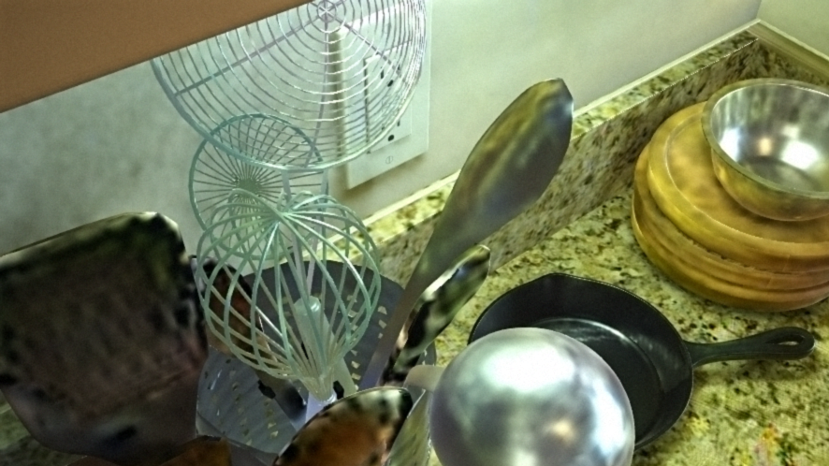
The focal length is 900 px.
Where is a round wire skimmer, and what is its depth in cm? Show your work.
Pixel: (364, 150)
Opposite edges: (205, 138), (423, 60)
Apparent size = √((423 − 205)² + (138 − 60)²) = 232 px
Physical size ≈ 11.3 cm
Depth = focal length × physical size / apparent size = 900 × 11.3 / 232 = 43.8 cm
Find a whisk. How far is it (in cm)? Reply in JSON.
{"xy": [316, 400], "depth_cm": 43.6}
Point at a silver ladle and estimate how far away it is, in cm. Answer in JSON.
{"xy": [559, 431], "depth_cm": 34.1}
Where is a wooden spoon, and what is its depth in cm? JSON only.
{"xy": [342, 452], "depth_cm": 35.4}
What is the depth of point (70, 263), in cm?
30.0
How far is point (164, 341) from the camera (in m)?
0.341
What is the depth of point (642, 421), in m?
0.628
